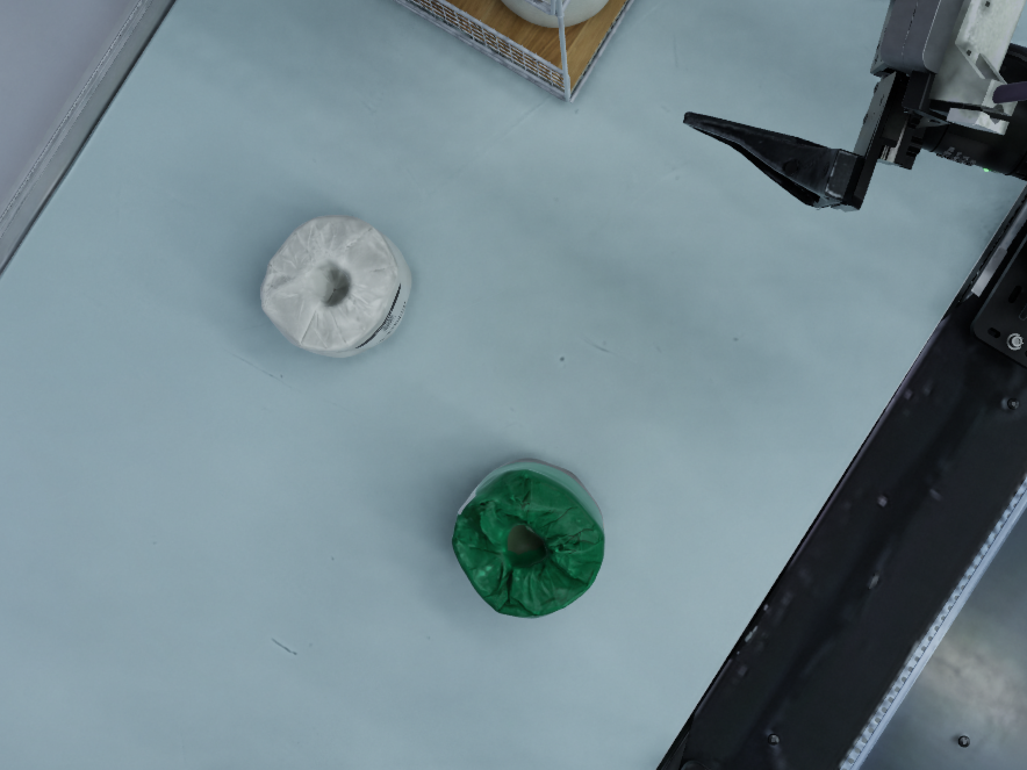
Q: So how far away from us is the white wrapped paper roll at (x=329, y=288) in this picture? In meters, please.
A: 1.048 metres
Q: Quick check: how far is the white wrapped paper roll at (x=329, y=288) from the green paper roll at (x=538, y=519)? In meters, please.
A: 0.248 metres
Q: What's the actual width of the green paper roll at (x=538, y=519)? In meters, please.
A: 0.123 metres
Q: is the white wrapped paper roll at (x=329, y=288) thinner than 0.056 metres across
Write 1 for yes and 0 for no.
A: 0
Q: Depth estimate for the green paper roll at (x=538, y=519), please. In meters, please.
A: 0.983 metres
